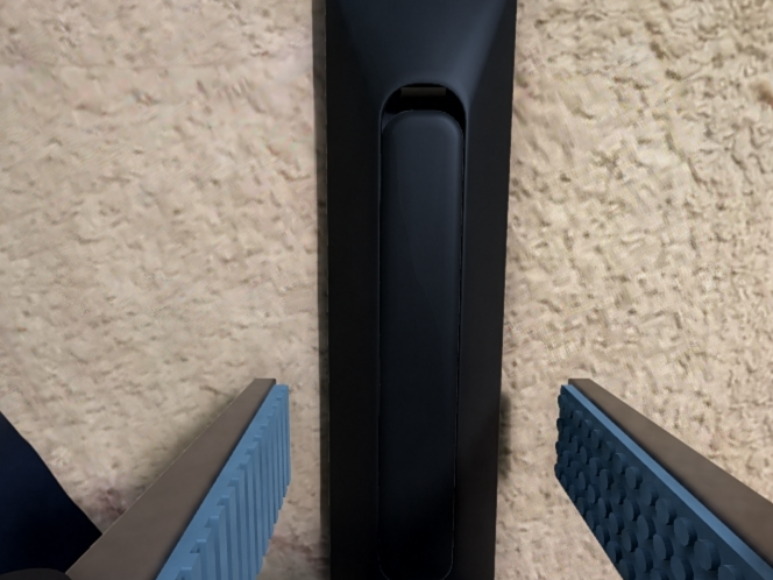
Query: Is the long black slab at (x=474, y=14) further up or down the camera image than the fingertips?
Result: The long black slab at (x=474, y=14) is further up in the camera image.
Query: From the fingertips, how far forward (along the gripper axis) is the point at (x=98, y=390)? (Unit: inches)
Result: About 0.8 in, forward only.
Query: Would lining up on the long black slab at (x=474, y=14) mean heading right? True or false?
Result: true
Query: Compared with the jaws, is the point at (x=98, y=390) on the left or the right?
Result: For the point at (x=98, y=390), it's left.
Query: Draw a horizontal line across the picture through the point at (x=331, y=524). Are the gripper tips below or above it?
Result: The gripper tips appear above the point at (x=331, y=524) in the picture.
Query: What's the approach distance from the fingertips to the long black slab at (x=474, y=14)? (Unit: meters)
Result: Looks like 0.008 m.
